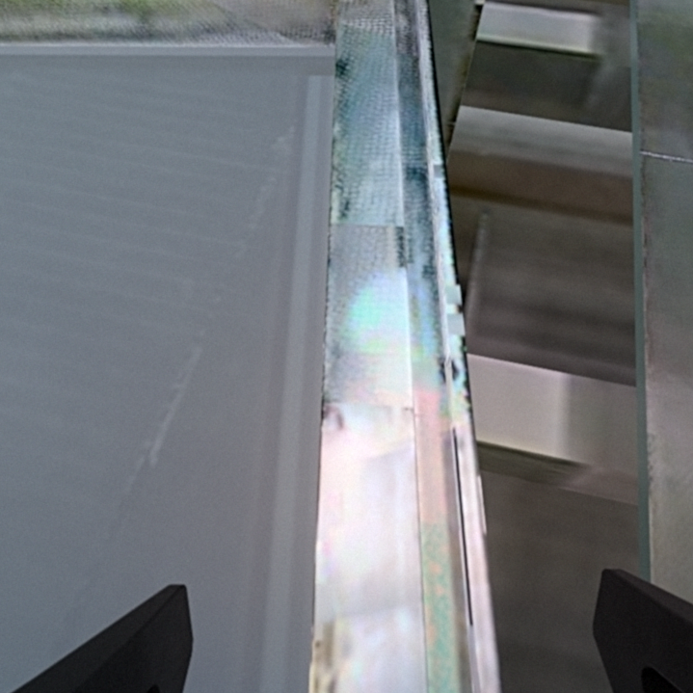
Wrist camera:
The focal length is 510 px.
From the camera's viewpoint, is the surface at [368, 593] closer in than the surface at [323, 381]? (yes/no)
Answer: yes
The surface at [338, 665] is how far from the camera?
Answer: about 10 centimetres
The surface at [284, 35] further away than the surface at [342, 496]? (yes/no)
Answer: yes
